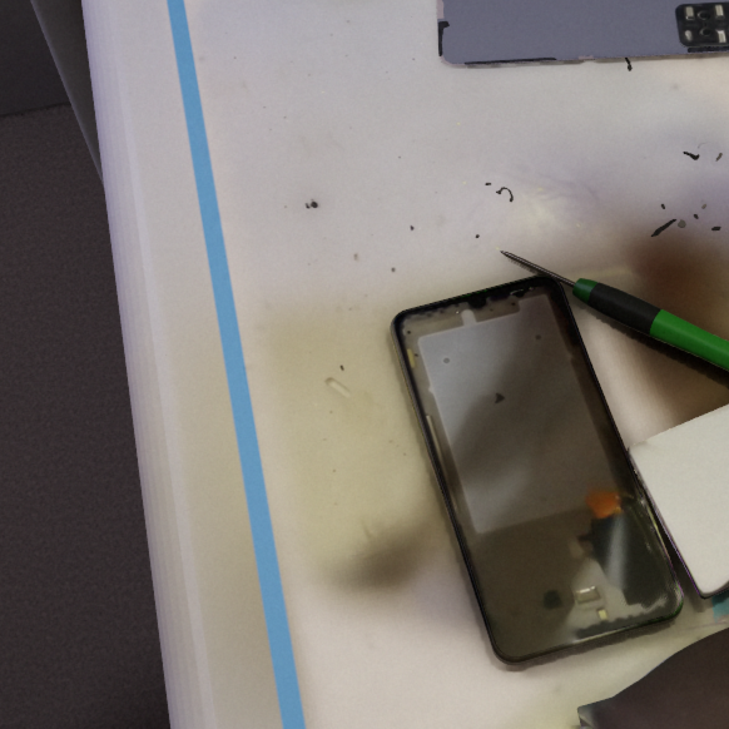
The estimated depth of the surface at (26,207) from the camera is 1.59 m.
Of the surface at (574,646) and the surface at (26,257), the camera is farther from the surface at (26,257).
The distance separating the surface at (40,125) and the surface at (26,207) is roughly 0.11 m.
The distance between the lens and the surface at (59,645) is 1.34 m.
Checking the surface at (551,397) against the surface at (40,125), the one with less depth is the surface at (551,397).
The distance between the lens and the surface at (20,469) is 1.43 m.
